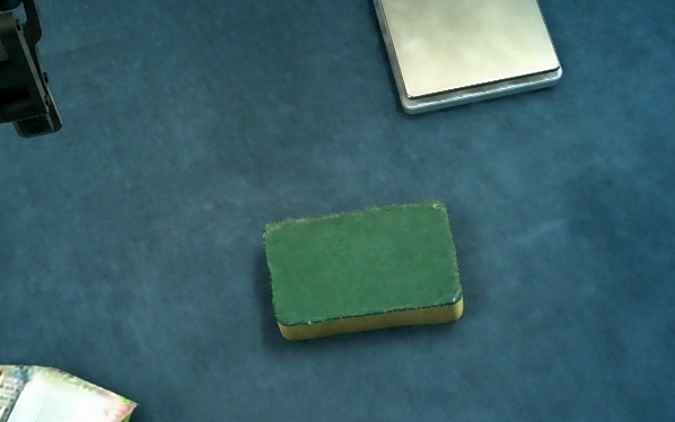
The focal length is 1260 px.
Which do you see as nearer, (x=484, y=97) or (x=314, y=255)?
(x=314, y=255)

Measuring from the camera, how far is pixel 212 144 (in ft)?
2.624

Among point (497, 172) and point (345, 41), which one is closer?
point (497, 172)

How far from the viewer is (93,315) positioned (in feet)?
2.445

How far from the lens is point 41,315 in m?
0.747

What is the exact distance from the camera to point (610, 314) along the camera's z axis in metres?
0.728

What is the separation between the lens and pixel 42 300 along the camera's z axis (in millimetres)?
752

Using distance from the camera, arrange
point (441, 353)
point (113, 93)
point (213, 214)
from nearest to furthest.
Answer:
point (441, 353) → point (213, 214) → point (113, 93)

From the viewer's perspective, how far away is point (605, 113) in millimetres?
795

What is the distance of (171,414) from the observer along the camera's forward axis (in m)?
0.712

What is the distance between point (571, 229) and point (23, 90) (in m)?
0.346

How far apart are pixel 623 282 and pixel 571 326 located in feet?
0.138

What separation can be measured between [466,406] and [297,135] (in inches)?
8.16

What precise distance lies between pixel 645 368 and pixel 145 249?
0.988 feet

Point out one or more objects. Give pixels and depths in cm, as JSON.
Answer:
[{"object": "kitchen scale", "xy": [431, 27], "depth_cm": 81.4}]

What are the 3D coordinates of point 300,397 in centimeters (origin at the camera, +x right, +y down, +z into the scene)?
(-2.1, 10.6, 71.3)

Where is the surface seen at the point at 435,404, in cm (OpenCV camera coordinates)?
(5.5, 10.8, 70.6)

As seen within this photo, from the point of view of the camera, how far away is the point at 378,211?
0.737 metres
